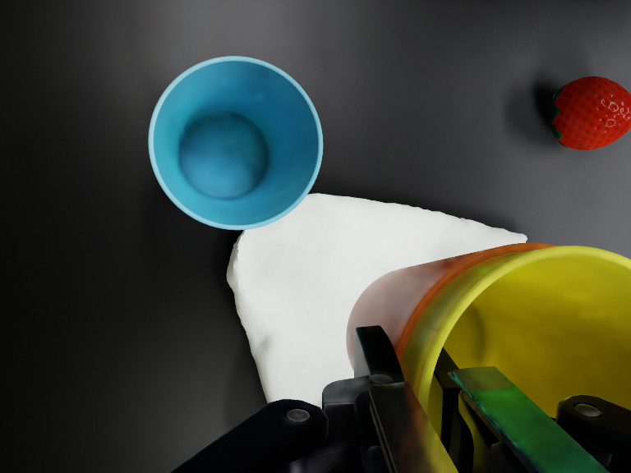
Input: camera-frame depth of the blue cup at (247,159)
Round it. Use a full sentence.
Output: From where the picture was taken, the blue cup at (247,159) is about 0.36 metres away.
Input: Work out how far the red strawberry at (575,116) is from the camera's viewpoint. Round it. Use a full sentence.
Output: By my estimate, the red strawberry at (575,116) is 0.37 metres from the camera.
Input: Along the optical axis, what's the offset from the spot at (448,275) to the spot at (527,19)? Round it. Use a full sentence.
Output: Relative to the spot at (448,275), the spot at (527,19) is further back by 0.24 metres.
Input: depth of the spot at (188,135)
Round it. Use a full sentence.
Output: Along the camera's viewing axis, the spot at (188,135) is 0.35 metres out.
